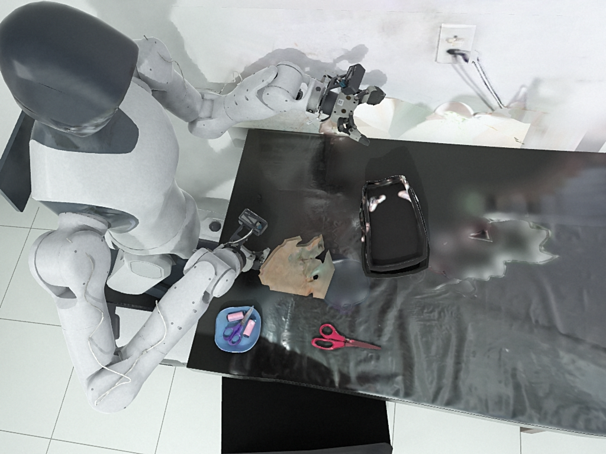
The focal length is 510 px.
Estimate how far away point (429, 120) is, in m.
1.476
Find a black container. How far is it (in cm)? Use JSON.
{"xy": [395, 221], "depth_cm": 140.4}
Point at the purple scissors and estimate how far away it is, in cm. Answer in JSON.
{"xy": [241, 326], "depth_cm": 139.2}
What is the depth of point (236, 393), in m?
1.640
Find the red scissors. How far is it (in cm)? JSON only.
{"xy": [340, 338], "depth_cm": 134.8}
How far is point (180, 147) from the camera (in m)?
1.879
